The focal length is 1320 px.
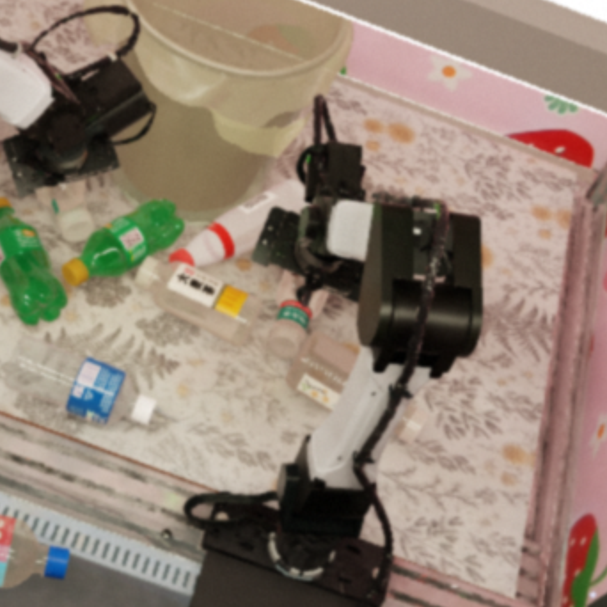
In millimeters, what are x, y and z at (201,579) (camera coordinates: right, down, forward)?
(-104, 281, 1331)

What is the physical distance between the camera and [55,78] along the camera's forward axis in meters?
1.330

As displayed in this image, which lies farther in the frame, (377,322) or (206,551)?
(206,551)

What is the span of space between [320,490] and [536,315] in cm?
55.9

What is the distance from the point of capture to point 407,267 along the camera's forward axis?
1.099 meters

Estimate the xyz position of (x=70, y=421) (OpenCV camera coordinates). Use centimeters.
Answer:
(-25.4, 12.9, 142.6)

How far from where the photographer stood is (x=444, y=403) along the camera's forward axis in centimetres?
158.4

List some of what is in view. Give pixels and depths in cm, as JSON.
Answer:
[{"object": "green plastic bottle", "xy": [32, 275], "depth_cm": 145.4}]

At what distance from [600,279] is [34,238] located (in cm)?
79.4

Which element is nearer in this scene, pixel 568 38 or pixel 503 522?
pixel 568 38

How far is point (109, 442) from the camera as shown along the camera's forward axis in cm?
142.3

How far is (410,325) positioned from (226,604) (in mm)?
404

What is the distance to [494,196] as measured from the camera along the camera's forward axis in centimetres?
182.7

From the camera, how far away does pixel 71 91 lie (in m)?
1.383

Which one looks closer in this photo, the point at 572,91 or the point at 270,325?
the point at 572,91

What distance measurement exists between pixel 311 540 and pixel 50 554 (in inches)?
10.17

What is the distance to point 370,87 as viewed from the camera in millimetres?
1914

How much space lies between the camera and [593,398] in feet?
5.459
